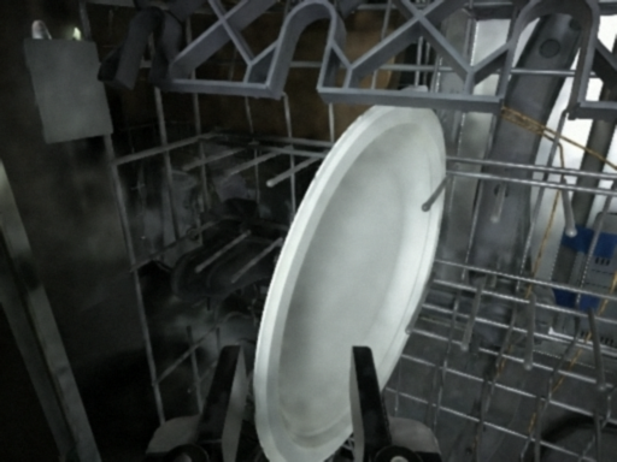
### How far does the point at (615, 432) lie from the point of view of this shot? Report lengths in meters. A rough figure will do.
0.86 meters

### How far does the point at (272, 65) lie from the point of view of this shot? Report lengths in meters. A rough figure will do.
0.14 meters

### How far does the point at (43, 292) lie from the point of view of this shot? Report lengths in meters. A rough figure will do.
0.17 meters

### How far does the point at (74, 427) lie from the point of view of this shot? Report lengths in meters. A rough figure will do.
0.19 meters

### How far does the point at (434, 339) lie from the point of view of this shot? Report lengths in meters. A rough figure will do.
1.02 meters

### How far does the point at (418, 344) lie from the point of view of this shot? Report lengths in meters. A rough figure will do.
1.05 meters

